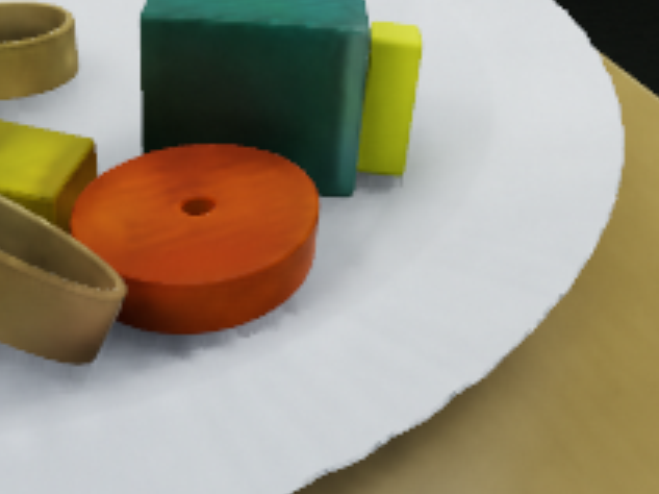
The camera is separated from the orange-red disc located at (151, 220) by 13.4 centimeters.
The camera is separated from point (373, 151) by 16.1 centimeters.
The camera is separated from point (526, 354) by 13.9 centimeters.
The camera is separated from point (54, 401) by 11.7 centimeters.
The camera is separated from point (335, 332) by 11.9 centimeters.
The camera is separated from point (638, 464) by 12.5 centimeters.
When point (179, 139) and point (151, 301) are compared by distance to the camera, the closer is point (151, 301).
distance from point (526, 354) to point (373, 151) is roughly 4.5 centimeters
